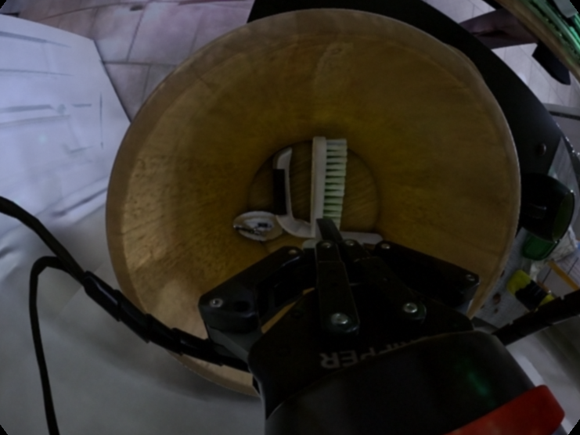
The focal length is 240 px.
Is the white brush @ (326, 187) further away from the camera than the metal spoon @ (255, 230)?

no

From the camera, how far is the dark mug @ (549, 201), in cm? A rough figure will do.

21

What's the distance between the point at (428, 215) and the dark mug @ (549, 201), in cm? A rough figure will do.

23

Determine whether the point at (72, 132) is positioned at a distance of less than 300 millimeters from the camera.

no

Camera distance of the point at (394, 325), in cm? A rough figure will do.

7

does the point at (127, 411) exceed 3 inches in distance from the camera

yes

